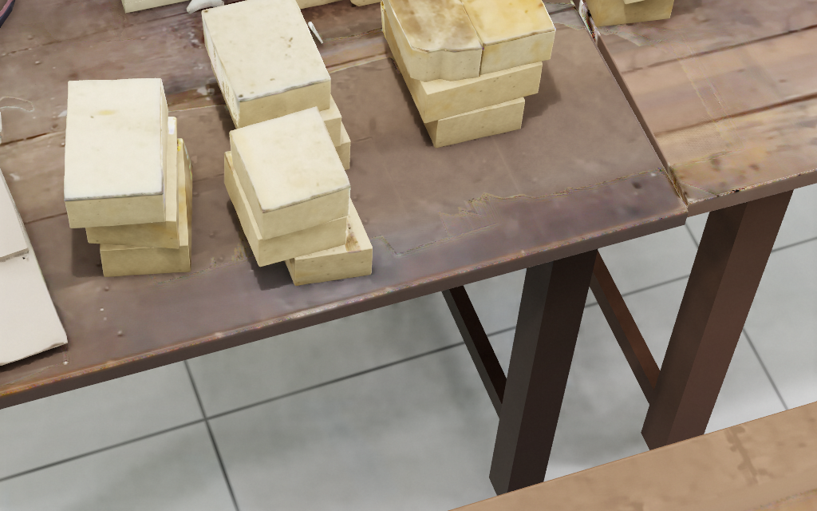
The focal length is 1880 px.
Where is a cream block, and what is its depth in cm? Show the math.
Pixel: (272, 172)
Edge pixels: (273, 119), (309, 227)
Size in pixels = √((309 − 273)² + (227 − 119)²) = 114 px
Physical size ≈ 11.4 cm
Depth = focal length × physical size ÷ size in pixels = 1880 × 11.4 ÷ 114 = 188.0 cm
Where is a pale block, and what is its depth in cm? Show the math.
Pixel: (107, 168)
Edge pixels: (65, 153), (166, 153)
Size in pixels = 166 − 65 = 101 px
Physical size ≈ 9.9 cm
Depth = focal length × physical size ÷ size in pixels = 1880 × 9.9 ÷ 101 = 184.3 cm
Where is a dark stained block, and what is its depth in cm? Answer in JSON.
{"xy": [444, 29], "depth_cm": 192.8}
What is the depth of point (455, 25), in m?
1.931
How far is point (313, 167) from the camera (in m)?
1.820
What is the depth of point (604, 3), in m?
2.104
